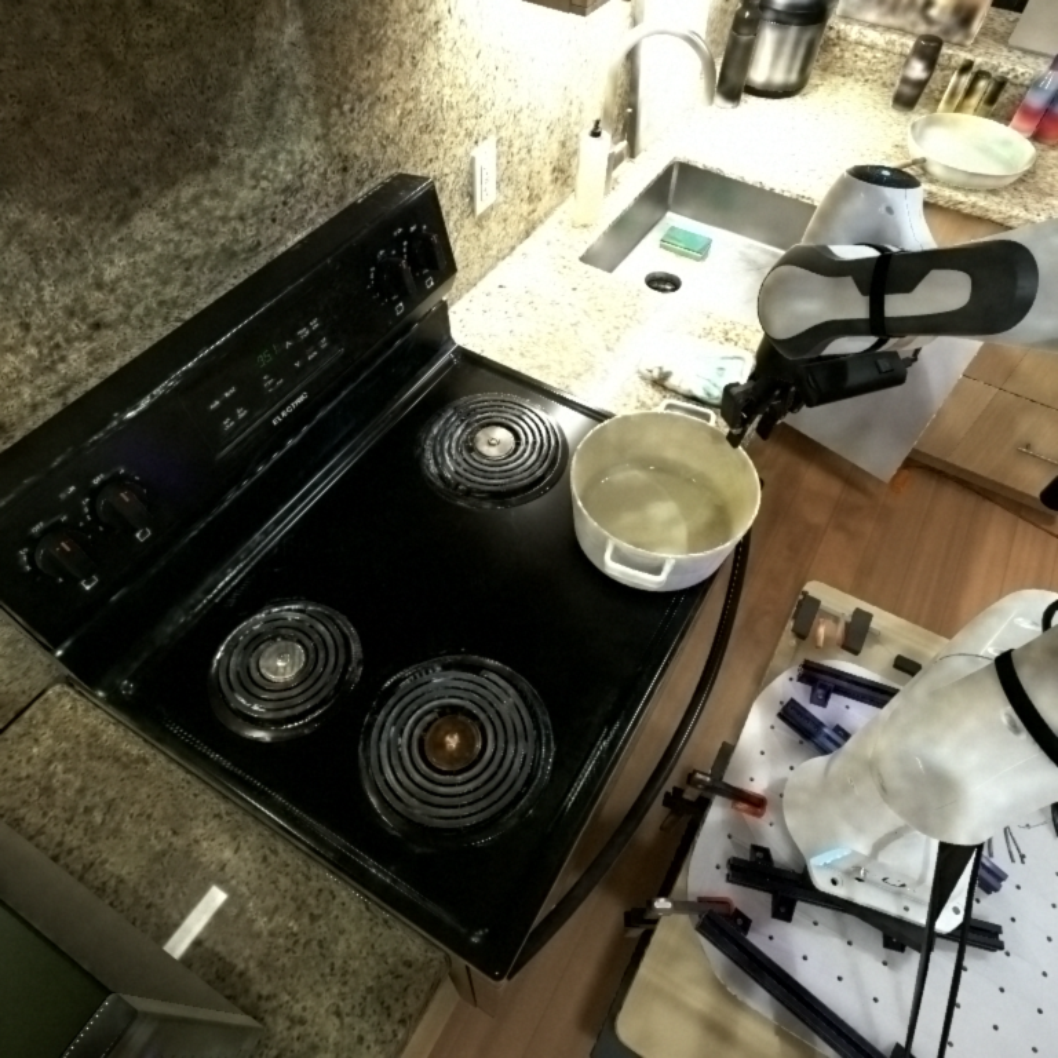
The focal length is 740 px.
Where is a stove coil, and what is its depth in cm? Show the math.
Location: (493, 448)
Endpoints: (432, 454), (555, 434)
Apparent span = √((555 − 432)² + (454 − 434)²) = 125 px
Actual span ≈ 19.1 cm
Distance = focal length × actual span ÷ apparent span = 740 × 19.1 ÷ 125 = 113.1 cm
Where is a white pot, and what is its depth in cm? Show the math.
Location: (633, 520)
Endpoints: (574, 527), (754, 467)
Apparent span = √((754 − 574)² + (527 − 467)²) = 190 px
Actual span ≈ 25.5 cm
Distance = focal length × actual span ÷ apparent span = 740 × 25.5 ÷ 190 = 99.3 cm
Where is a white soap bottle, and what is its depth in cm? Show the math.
Location: (584, 201)
Endpoints: (586, 223), (596, 114)
Apparent span = √((596 − 586)² + (223 − 114)²) = 109 px
Actual span ≈ 21.1 cm
Distance = focal length × actual span ÷ apparent span = 740 × 21.1 ÷ 109 = 143.2 cm
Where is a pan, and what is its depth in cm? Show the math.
Location: (992, 159)
Endpoints: (908, 134), (1030, 169)
Apparent span = √((1030 − 908)² + (169 − 134)²) = 127 px
Actual span ≈ 28.8 cm
Distance = focal length × actual span ÷ apparent span = 740 × 28.8 ÷ 127 = 167.8 cm
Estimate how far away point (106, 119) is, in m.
0.693
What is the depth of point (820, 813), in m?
0.814
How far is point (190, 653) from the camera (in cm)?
91.7
